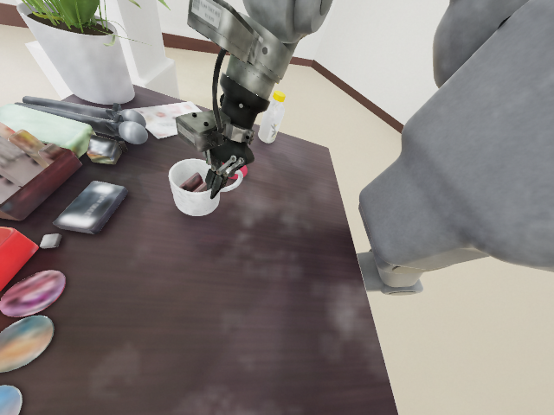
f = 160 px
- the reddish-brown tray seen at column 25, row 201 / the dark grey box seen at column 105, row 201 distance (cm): 9.9
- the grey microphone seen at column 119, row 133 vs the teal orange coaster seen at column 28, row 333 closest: teal orange coaster
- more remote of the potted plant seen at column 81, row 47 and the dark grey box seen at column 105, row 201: potted plant
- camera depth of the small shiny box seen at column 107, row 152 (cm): 37.1
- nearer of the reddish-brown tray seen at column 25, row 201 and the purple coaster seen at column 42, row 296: purple coaster
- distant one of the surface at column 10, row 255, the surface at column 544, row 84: surface at column 10, row 255
